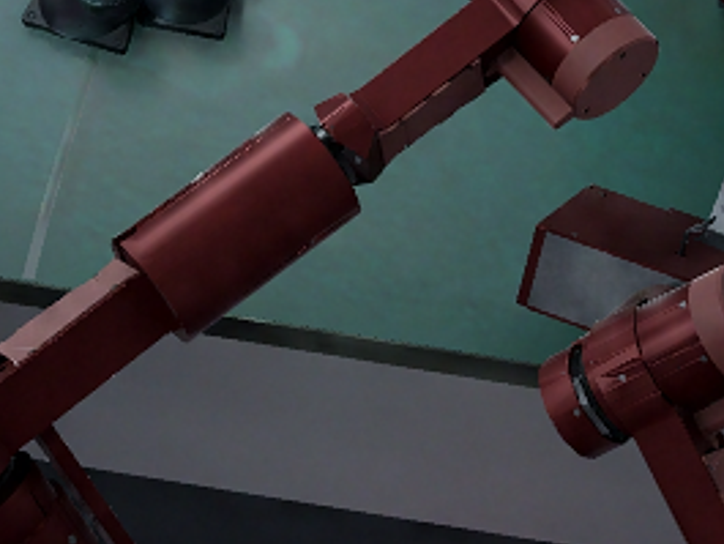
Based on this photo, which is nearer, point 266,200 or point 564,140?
point 266,200

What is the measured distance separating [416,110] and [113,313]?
17.2cm

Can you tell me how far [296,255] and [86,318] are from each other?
105 millimetres

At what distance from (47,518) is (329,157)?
8.33 inches

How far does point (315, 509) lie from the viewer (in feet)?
8.744

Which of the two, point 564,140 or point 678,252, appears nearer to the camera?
point 678,252

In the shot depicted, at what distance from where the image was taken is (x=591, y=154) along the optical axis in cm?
238.6

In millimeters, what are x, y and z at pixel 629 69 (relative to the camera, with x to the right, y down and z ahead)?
(127, -96, 2093)

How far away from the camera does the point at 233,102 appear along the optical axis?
7.957ft

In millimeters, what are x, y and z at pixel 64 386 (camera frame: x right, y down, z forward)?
(-137, 53, 2044)

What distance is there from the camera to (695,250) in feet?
7.166

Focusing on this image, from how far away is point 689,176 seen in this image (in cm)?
237.3

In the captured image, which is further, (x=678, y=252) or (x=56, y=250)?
(x=56, y=250)

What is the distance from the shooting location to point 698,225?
2.192m

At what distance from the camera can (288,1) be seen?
2.456 metres

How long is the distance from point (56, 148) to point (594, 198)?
0.349m

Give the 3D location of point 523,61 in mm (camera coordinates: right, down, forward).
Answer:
(76, -100, 2097)

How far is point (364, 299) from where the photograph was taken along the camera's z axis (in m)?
2.353

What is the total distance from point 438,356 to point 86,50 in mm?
279

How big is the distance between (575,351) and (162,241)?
7.77 inches

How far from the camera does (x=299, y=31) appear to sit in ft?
8.022
